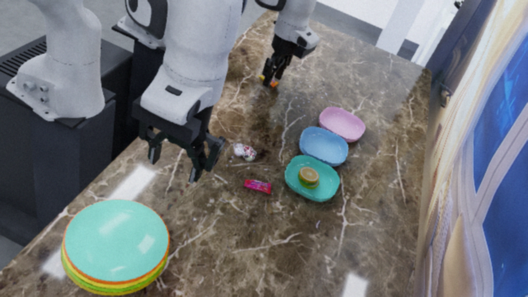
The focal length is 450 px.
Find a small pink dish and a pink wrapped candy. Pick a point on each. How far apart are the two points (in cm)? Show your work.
Small pink dish: pixel (346, 122), depth ≈ 135.6 cm
Pink wrapped candy: pixel (250, 184), depth ≈ 103.9 cm
Gap in the image plane ≈ 32.1 cm
Depth gap = 135.6 - 103.9 = 31.7 cm
Distance = √(gap in the image plane² + depth gap²) = √(32.1² + 31.7²) = 45.1 cm
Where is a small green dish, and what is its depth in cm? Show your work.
Location: (332, 184)
Edges: (287, 166), (336, 191)
Size in the image = √((336 - 287)² + (191 - 166)²) = 55 px
True size ≈ 13.4 cm
Depth = focal length × true size / size in the image = 450 × 13.4 / 55 = 109.6 cm
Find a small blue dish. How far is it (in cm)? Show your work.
Location: (337, 152)
Edges: (301, 136), (346, 156)
Size in the image = √((346 - 301)² + (156 - 136)²) = 49 px
True size ≈ 13.3 cm
Depth = focal length × true size / size in the image = 450 × 13.3 / 49 = 122.1 cm
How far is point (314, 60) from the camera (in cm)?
160.2
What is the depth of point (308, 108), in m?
1.361
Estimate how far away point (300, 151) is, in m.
1.198
